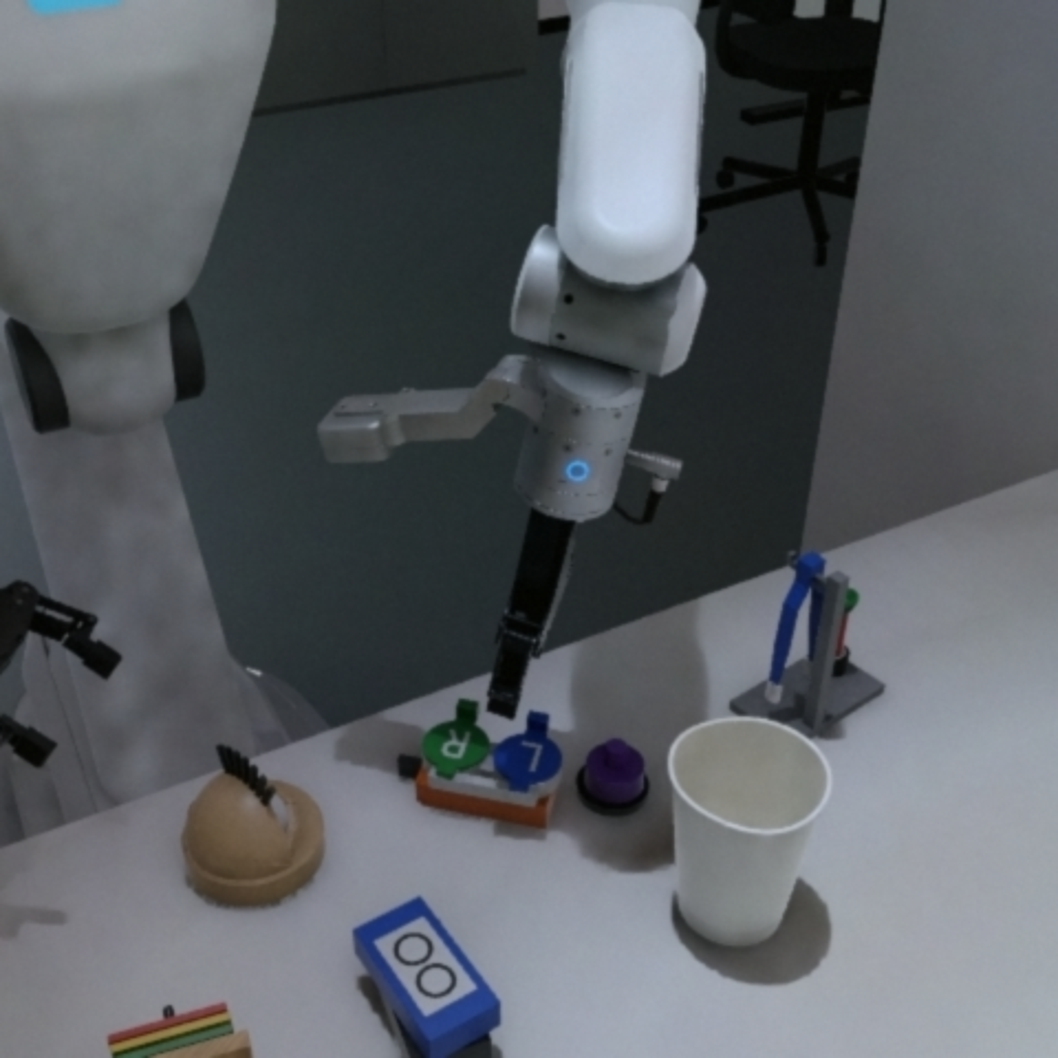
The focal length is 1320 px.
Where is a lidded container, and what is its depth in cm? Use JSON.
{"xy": [536, 772], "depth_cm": 83.2}
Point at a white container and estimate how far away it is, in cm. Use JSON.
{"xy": [743, 792], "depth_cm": 78.6}
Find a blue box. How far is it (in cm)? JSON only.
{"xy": [404, 946], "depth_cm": 72.0}
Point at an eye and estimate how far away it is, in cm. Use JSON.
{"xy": [276, 829], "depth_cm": 78.4}
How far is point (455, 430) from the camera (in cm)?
72.9
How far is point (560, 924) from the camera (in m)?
0.780
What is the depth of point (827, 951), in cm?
76.0
